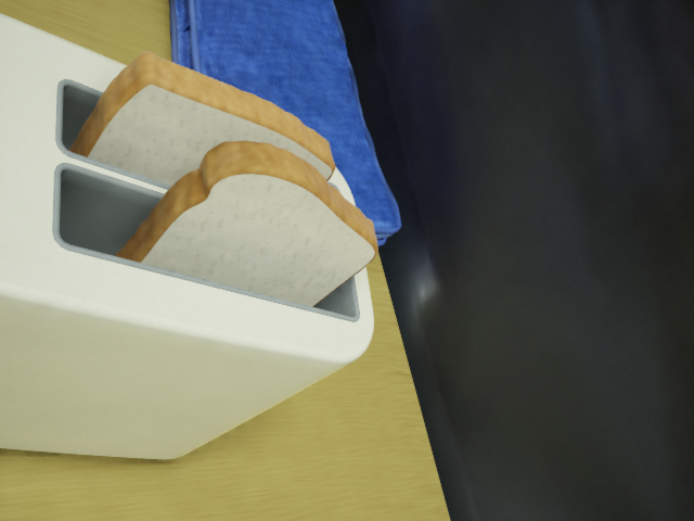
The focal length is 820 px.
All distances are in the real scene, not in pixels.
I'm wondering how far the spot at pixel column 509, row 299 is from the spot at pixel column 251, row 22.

The Euclidean distance from the spot at pixel column 251, row 22 to the spot at pixel column 509, row 299 measures 0.310m.

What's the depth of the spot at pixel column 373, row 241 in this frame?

The camera sees the spot at pixel column 373, row 241 at a depth of 0.377m.

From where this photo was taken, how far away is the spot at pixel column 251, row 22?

From the lens, the spot at pixel column 251, row 22 is about 0.683m away.

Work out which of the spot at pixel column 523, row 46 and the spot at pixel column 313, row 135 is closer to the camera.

Checking the spot at pixel column 523, row 46 against the spot at pixel column 313, row 135, the one with less depth is the spot at pixel column 313, row 135.

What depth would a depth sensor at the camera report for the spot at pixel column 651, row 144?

The z-distance from the camera to the spot at pixel column 651, row 144 is 0.480m.

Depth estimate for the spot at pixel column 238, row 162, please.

Along the camera's viewing axis, the spot at pixel column 238, row 162 is 0.317m out.

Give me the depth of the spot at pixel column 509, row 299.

The distance from the camera to the spot at pixel column 509, row 299 is 0.627m.

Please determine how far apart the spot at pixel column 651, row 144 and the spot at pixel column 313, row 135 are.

Between the spot at pixel column 651, row 144 and the spot at pixel column 313, row 135, the distance is 0.216m.

